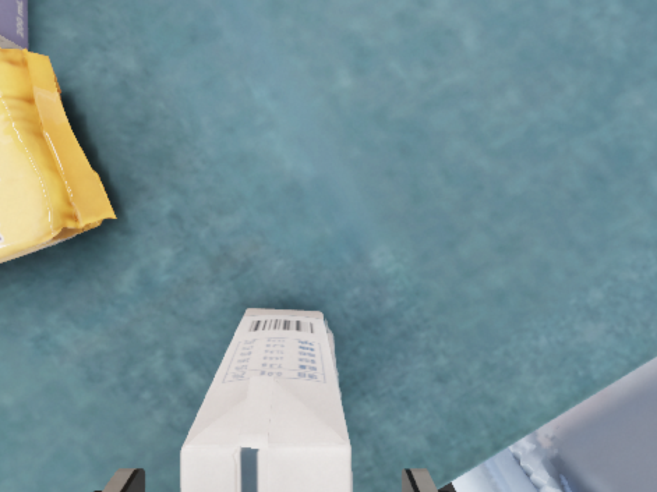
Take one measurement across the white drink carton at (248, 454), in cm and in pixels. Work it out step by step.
Real span ≈ 4.1 cm
Edge pixels: (181, 454), (351, 454)
Span in the image = 351 − 181 = 170 px
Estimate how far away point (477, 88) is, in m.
0.19
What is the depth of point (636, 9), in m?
0.19
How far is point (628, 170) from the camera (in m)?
0.19
